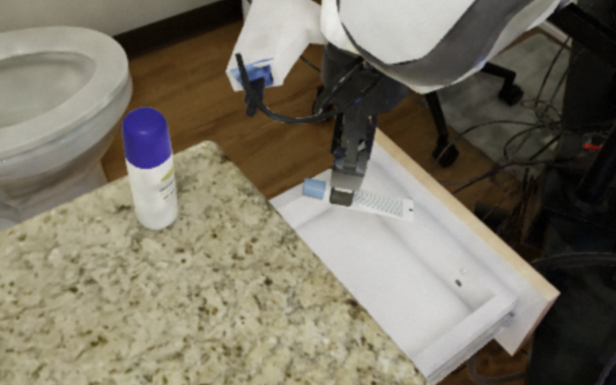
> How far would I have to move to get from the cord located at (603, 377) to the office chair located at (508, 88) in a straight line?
1499 millimetres
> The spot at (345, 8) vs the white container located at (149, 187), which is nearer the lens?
the spot at (345, 8)
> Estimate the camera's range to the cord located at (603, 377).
629 millimetres
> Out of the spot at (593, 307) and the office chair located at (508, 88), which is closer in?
the spot at (593, 307)
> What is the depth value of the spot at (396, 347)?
548 millimetres
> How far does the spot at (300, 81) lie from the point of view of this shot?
2014 millimetres
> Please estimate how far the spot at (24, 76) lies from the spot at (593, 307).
1249 millimetres
